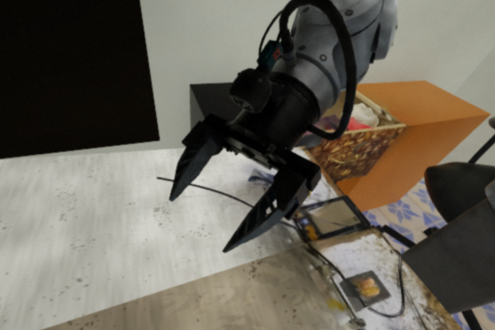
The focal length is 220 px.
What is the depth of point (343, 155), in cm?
83.2
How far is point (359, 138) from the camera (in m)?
0.79
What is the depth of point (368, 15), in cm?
20.4
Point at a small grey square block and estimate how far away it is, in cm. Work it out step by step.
Position in the image: (357, 290)
Opposite edges: (347, 298), (381, 281)
Apparent size = √((381 − 347)² + (298 − 281)²) = 38 px
Physical size ≈ 5.8 cm
Distance from the camera = focal length × physical size ÷ apparent size = 220 × 5.8 ÷ 38 = 33.6 cm
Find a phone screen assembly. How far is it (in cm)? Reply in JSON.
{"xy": [333, 222], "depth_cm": 42.9}
